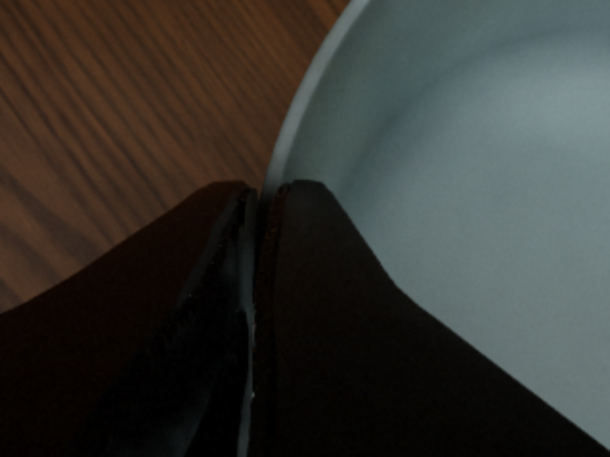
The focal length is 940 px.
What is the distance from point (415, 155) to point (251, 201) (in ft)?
0.183

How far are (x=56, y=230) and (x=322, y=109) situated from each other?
0.187m

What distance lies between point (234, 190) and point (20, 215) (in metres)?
0.198

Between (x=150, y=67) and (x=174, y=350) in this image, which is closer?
(x=174, y=350)

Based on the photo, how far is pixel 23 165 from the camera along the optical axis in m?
0.271

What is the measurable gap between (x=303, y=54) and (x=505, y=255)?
15.8 centimetres

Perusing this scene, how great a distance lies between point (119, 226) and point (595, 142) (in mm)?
161

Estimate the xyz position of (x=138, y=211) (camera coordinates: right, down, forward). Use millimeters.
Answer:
(-48, -5, 273)

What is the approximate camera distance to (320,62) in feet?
0.306

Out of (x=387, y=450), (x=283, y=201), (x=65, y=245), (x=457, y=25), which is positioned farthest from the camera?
(x=65, y=245)

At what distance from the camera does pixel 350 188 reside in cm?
13.4

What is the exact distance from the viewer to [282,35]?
0.284m

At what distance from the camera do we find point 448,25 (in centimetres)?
12.2

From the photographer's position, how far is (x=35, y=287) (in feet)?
0.877

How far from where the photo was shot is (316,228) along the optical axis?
0.073m

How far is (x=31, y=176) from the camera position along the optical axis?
27.1 cm

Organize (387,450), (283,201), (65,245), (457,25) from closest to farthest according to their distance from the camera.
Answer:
(387,450), (283,201), (457,25), (65,245)

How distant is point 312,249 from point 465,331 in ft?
0.244

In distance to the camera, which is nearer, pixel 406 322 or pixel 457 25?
pixel 406 322

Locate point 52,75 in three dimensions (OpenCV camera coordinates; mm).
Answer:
(-73, -44, 275)

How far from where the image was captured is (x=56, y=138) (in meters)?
0.273

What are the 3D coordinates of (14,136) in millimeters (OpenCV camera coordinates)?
(-83, -26, 272)

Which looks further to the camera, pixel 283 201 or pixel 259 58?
pixel 259 58
